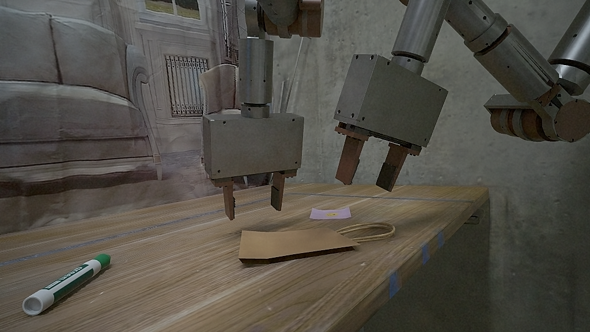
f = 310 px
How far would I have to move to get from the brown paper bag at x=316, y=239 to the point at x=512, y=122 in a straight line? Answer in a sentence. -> The distance from the brown paper bag at x=316, y=239 to the point at x=512, y=122 is 400 millimetres.
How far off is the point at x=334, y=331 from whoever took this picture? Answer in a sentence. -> From the viewpoint of this photo, the point at x=334, y=331 is 229 millimetres away.
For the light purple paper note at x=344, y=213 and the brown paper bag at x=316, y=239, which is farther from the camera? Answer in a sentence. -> Ranking the light purple paper note at x=344, y=213 and the brown paper bag at x=316, y=239 by depth, the farther comes out as the light purple paper note.
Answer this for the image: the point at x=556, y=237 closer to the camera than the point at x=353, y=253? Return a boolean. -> false
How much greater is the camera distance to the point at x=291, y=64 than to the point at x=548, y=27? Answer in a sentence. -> With the point at x=548, y=27 set to zero depth, the point at x=291, y=64 sits at 532 millimetres.
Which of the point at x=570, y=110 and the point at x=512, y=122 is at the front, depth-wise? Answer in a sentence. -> In the depth comparison of the point at x=570, y=110 and the point at x=512, y=122, the closer one is the point at x=570, y=110.
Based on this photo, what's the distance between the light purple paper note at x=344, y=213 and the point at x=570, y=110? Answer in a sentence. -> The distance separating the light purple paper note at x=344, y=213 and the point at x=570, y=110 is roughly 380 millimetres.
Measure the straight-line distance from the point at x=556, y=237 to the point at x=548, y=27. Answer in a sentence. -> A straight line from the point at x=556, y=237 to the point at x=548, y=27 would be 474 millimetres long.
